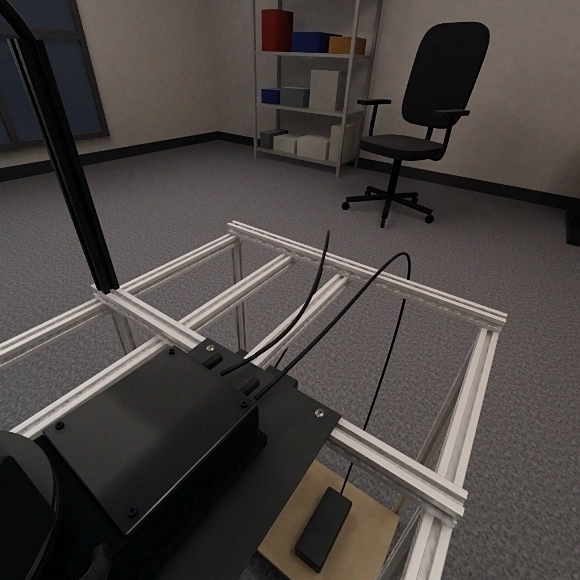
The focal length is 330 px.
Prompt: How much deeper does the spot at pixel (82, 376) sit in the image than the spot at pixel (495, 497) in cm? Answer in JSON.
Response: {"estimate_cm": 25.9}

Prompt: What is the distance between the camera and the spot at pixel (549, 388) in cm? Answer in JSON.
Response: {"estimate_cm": 113.7}

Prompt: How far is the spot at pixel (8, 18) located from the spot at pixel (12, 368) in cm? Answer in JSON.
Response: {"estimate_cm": 121.7}

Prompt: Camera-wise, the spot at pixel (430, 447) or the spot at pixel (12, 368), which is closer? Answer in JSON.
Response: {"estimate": "spot at pixel (430, 447)"}

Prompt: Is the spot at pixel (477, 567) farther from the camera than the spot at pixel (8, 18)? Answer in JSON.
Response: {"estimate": true}

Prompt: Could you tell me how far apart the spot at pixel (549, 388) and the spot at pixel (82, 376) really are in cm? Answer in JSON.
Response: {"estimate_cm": 158.8}

